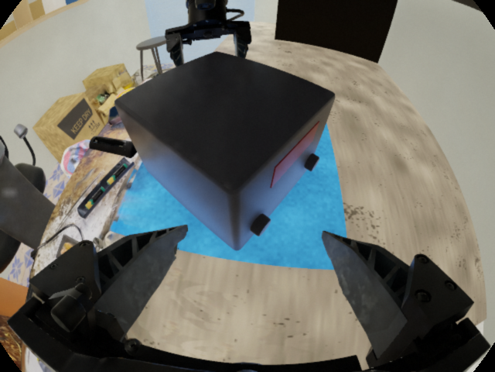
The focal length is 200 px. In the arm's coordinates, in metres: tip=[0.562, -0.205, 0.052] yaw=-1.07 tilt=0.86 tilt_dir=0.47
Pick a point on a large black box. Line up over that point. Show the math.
Large black box: at (254, 144)
Going straight down, the gripper lands at: (248, 269)
Offset right in the image ≈ -0.005 m (as if seen from straight overhead; perspective puts the point's pixel right of the landing spot)
Offset up in the image ≈ 0.058 m
Image right, in the arm's axes = (cos(yaw), sin(yaw)) = (cos(-1.07), sin(-1.07)) = (0.480, -0.877)
Image up, in the arm's axes = (-sin(yaw), cos(yaw)) = (0.877, 0.480)
Move = offset right × image right + offset up × image up = -0.005 × (0.480, -0.877) + 0.058 × (0.877, 0.480) = (0.048, 0.032) m
Target = tip + move = (0.562, -0.205) + (0.048, 0.032) = (0.610, -0.173) m
Length of the move = √(0.048² + 0.032²) = 0.058 m
Lined up already (within 0.02 m)? 0.058 ≥ 0.02, so no
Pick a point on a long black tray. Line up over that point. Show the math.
Long black tray: at (82, 210)
Going straight down, the gripper lands at: (248, 269)
Offset right in the image ≈ -0.272 m
Offset up in the image ≈ 0.044 m
Image right, in the arm's axes = (cos(yaw), sin(yaw)) = (cos(-1.07), sin(-1.07)) = (0.480, -0.877)
Image up, in the arm's axes = (-sin(yaw), cos(yaw)) = (0.877, 0.480)
Move = offset right × image right + offset up × image up = -0.272 × (0.480, -0.877) + 0.044 × (0.877, 0.480) = (-0.092, 0.260) m
Target = tip + move = (0.562, -0.205) + (-0.092, 0.260) = (0.470, 0.055) m
Length of the move = √((-0.092)² + 0.260²) = 0.276 m
Lined up already (within 0.02 m)? 0.276 ≥ 0.02, so no
